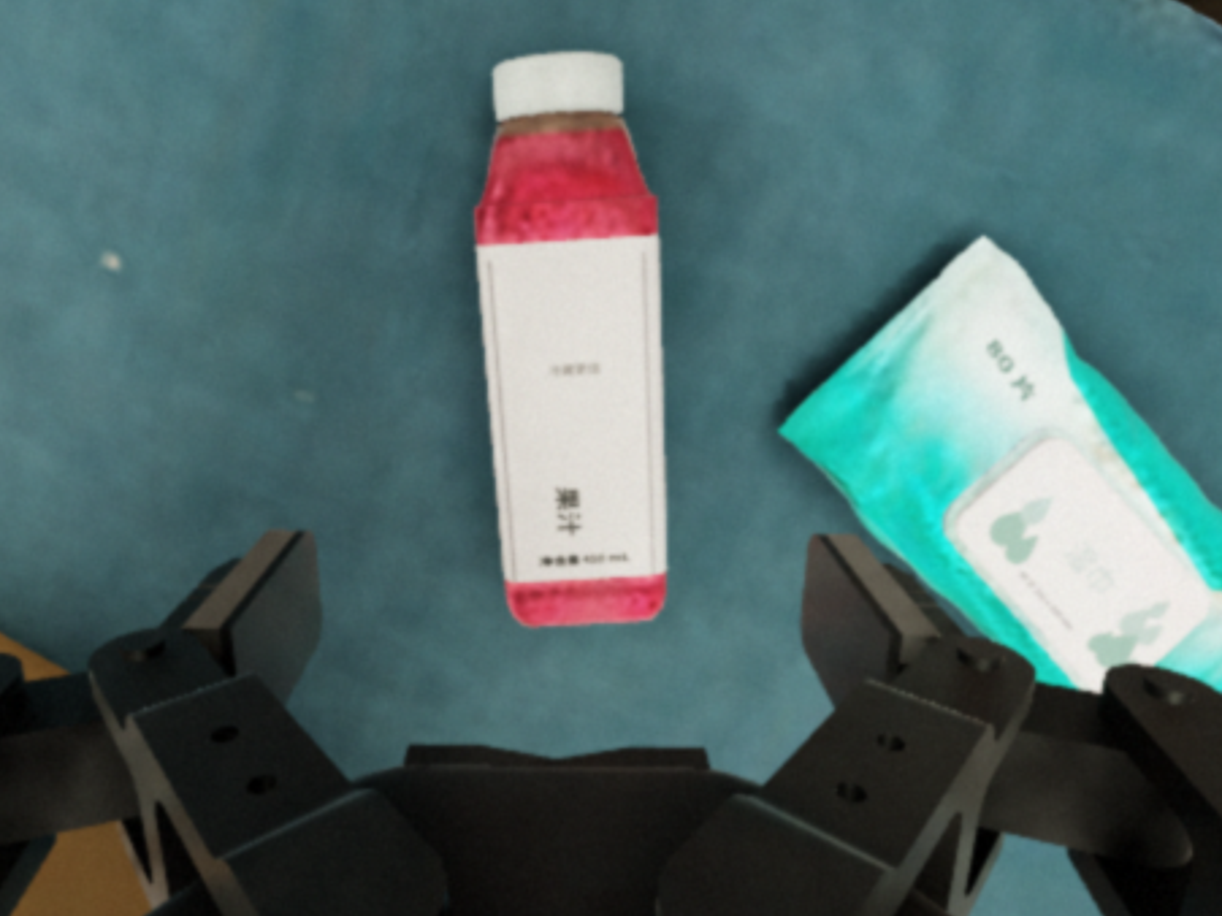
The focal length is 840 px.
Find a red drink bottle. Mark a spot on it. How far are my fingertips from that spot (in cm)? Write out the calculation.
Where the fingertips would meet: at (560, 568), depth ~ 15.3 cm
Red drink bottle: at (540, 307), depth ~ 25.1 cm
Ahead = object depth - fingertip depth = 25.1 - 15.3 = 9.8 cm
Right of the fingertips ~ -0.5 cm
Down from the fingertips ~ -6.5 cm
Distance = sqrt(ahead**2 + right**2 + down**2) = sqrt(9.8**2 + (-0.5)**2 + (-6.5)**2) = 11.8 cm
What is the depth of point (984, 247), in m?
0.282
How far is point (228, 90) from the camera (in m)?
0.289
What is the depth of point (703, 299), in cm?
30.9
